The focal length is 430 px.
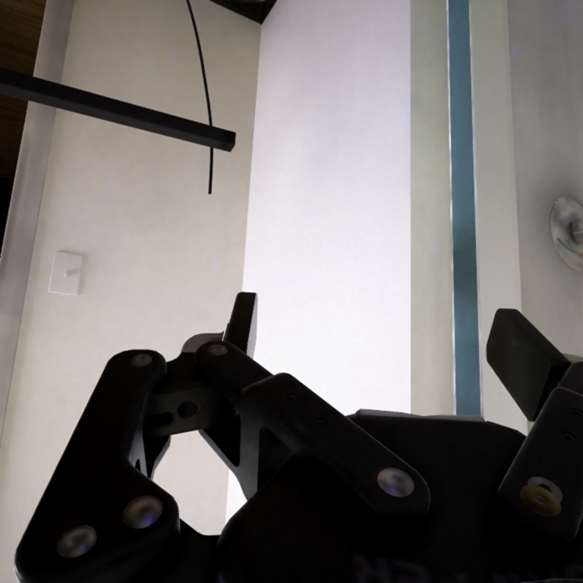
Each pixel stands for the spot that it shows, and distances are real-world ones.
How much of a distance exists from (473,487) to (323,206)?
1.010 meters

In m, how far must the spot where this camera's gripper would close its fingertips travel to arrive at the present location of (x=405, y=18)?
0.915

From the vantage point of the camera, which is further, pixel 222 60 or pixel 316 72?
pixel 222 60

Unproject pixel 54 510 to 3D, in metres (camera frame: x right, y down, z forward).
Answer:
(-0.038, 0.035, 0.069)

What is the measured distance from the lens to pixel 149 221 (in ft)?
4.394

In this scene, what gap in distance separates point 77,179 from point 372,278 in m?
0.927

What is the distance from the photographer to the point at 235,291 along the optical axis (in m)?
1.445

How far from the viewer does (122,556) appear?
0.209 feet

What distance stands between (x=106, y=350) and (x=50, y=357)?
14.0cm

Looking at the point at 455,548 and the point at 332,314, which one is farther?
the point at 332,314

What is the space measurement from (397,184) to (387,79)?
24.7cm

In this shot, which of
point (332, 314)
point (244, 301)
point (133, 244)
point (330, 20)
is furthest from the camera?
point (133, 244)

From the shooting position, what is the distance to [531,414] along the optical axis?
131 millimetres

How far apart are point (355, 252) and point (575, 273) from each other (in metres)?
0.544

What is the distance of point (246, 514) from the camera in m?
0.073

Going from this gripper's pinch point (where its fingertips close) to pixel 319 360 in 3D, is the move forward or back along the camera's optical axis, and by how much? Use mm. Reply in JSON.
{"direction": "forward", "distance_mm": 811}

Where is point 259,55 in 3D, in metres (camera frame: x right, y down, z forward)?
(-0.121, -0.887, 1.622)

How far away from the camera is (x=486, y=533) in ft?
0.236

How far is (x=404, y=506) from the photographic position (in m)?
0.069

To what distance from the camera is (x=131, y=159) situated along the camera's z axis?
1338 millimetres

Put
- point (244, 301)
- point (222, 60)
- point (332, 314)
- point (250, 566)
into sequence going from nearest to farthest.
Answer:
point (250, 566), point (244, 301), point (332, 314), point (222, 60)

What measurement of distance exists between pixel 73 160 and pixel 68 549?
4.592 feet

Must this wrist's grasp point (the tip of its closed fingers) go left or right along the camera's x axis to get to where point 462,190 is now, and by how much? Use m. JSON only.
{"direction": "right", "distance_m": 0.033}

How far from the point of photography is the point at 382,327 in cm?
80.7

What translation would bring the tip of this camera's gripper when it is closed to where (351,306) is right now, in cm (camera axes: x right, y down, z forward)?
(9.5, 2.4, 72.9)

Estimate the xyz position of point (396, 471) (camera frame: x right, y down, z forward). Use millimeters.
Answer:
(18, 31, 74)
